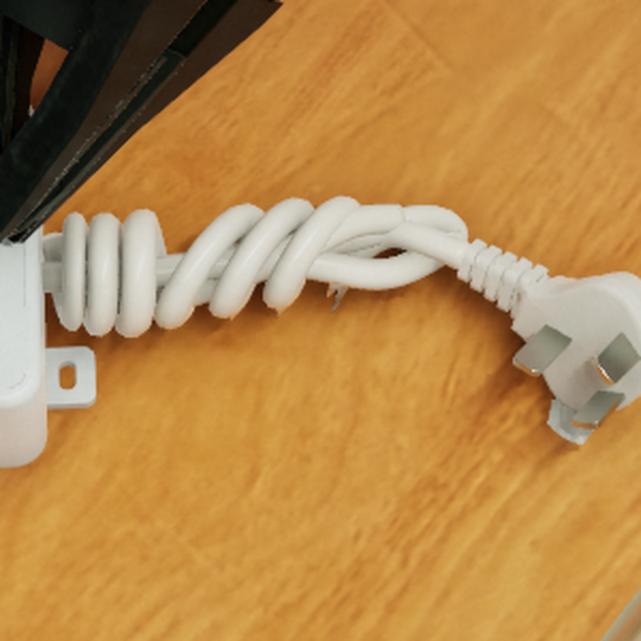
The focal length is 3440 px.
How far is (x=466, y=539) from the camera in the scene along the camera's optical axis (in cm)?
71.5

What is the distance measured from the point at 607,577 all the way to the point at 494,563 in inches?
0.92

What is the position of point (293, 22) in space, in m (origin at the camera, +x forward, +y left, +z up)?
(0.783, 0.006, 0.068)

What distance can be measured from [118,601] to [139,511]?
2.1 centimetres

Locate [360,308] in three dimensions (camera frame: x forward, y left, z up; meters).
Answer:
(0.743, -0.009, 0.003)

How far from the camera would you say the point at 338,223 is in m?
0.724

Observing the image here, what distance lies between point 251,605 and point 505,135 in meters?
0.130

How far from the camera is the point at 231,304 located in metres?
0.719

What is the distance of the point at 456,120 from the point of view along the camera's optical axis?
2.524 ft

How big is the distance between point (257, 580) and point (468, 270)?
0.268 ft

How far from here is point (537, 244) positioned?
0.753 m

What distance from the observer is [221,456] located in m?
0.724

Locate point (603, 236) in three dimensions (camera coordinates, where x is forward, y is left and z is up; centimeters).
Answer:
(75.4, -6.2, 1.8)

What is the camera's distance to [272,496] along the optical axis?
0.719 m

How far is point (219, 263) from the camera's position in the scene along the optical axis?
721 mm

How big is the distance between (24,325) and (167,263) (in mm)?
35

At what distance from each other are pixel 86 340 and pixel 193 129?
59 millimetres

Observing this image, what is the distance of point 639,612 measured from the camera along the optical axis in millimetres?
717
